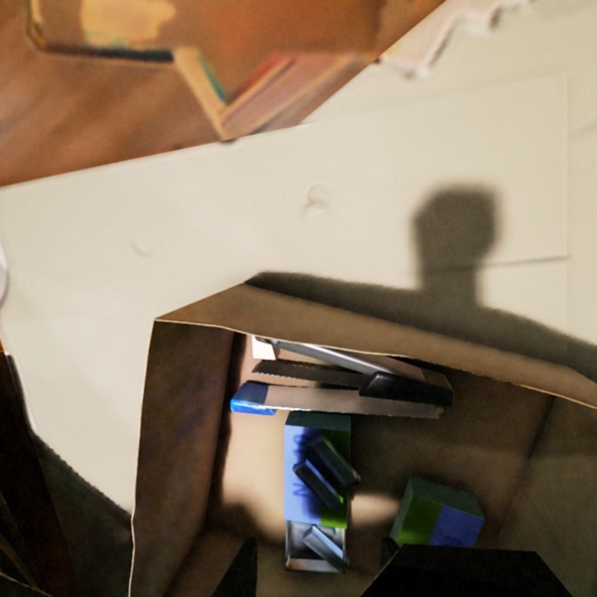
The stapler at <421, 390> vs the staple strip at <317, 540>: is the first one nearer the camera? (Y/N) Y
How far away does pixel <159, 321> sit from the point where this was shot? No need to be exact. about 10 cm
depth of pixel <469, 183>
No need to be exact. about 14 cm
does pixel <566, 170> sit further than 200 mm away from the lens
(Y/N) N
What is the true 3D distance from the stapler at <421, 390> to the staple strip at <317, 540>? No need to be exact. about 10 cm
